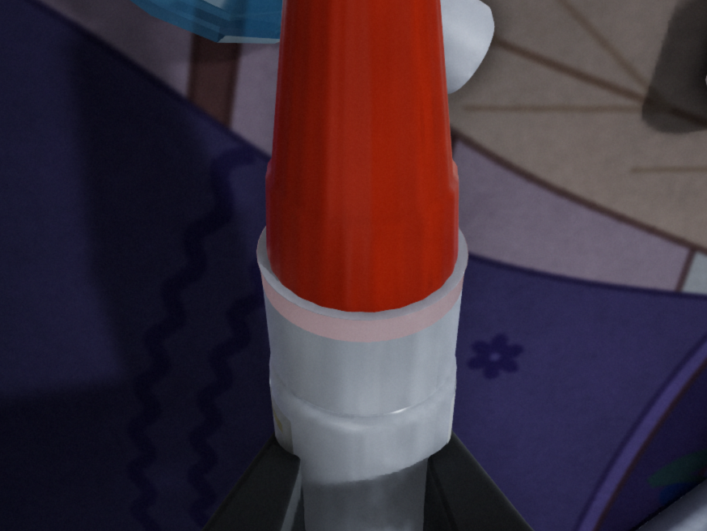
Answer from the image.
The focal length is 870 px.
Q1. Distance from the spot at (365, 435) to the glue bottle at (370, 379) in m?
A1. 0.008 meters

Q2. Given the spot at (127, 194) and the glue bottle at (370, 379), return the one farther from the camera.
A2. the spot at (127, 194)

Q3. Determine whether the spot at (693, 107) is positioned farther from the camera than the spot at (389, 382).
A3. yes

Q4. Taking the spot at (421, 448) as the reference, how far behind it is the spot at (117, 169) in depth in m?
A4. 0.037 meters

Q5. Estimate how far from the lens the spot at (365, 435) is. Report lengths in m.
A5. 0.089 meters

Q6. Give the depth of the spot at (635, 332) relative to the camera. Report lengths in m.
A6. 0.146 meters

